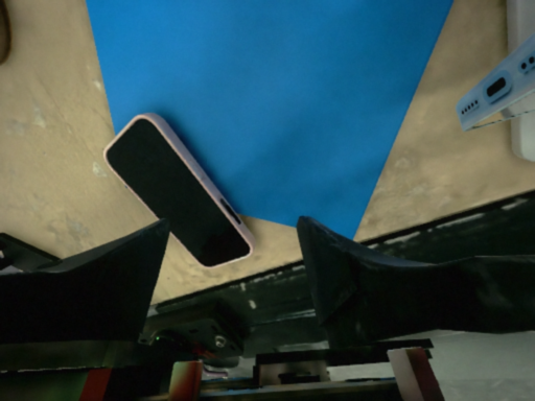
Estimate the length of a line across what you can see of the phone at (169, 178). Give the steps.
Real size ≈ 15.1 cm
Endpoints: (123, 129), (243, 258)
Size in pixels = √((243 - 123)² + (258 - 129)²) = 176 px
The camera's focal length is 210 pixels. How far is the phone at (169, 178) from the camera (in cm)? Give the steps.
Depth = focal length · real size / size in pixels = 210 · 15.1 / 176 = 18.0 cm
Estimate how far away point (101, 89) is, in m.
0.177
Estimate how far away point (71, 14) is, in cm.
15.5
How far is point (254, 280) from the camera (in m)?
0.236
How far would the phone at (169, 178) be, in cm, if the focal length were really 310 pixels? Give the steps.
Depth = focal length · real size / size in pixels = 310 · 15.1 / 176 = 26.6 cm
